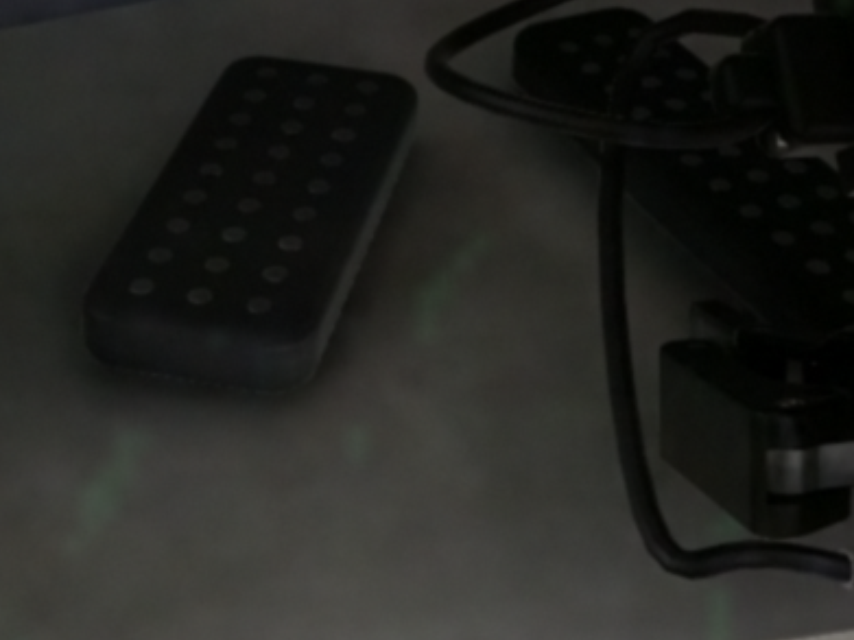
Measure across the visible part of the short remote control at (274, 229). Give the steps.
Real size ≈ 6.3 cm
Endpoints: (155, 178), (360, 266)
Size in pixels = sqrt((360 - 155)^2 + (266 - 178)^2) = 223 px
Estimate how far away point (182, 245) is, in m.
0.485
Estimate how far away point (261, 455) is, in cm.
44.7
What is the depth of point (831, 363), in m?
0.404
